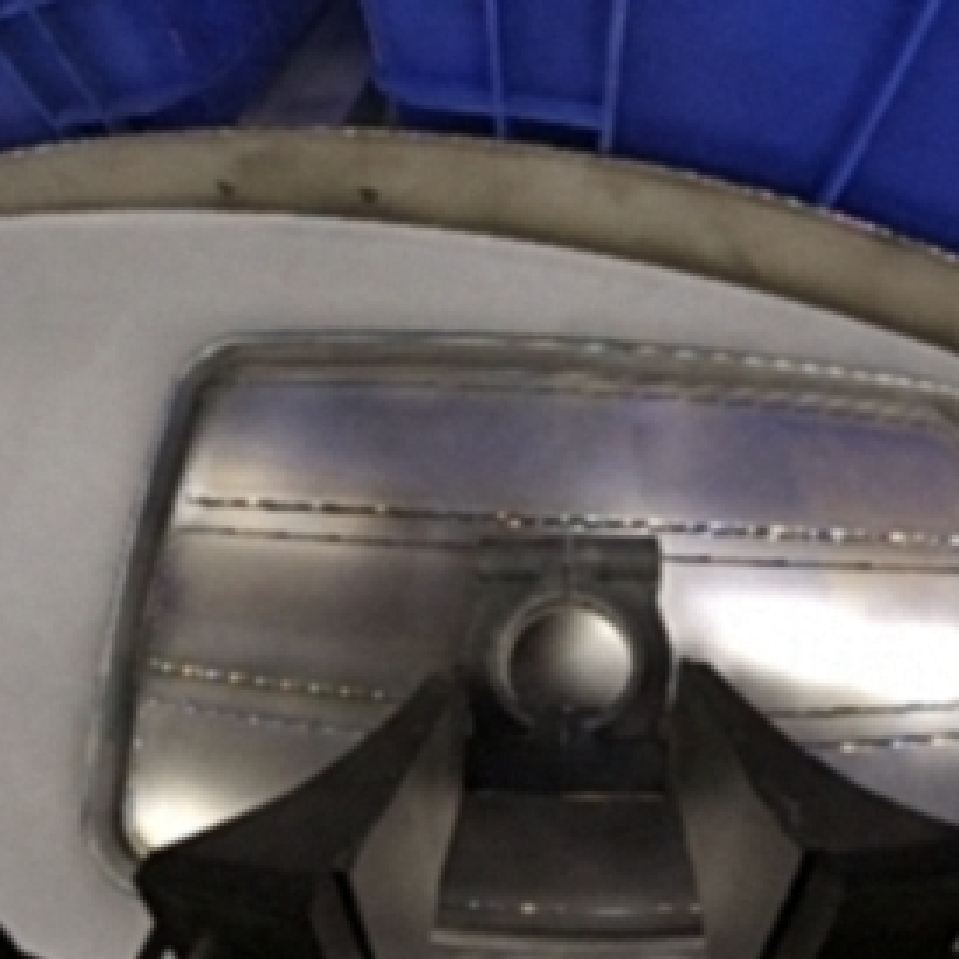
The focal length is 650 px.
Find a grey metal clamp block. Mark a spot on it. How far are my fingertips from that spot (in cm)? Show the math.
Where the fingertips would meet: pixel (567, 705), depth ≈ 12.2 cm
Grey metal clamp block: pixel (596, 575), depth ≈ 12.5 cm
Forward = object depth − fingertip depth = 12.5 − 12.2 = 0.3 cm
Right of the fingertips ≈ 0.6 cm
Down from the fingertips ≈ -2.5 cm
Total distance = √(forward² + right² + down²) = √(0.3² + 0.6² + (-2.5)²) = 2.6 cm
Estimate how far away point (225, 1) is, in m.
0.143
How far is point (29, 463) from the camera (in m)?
0.158
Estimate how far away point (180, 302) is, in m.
0.181
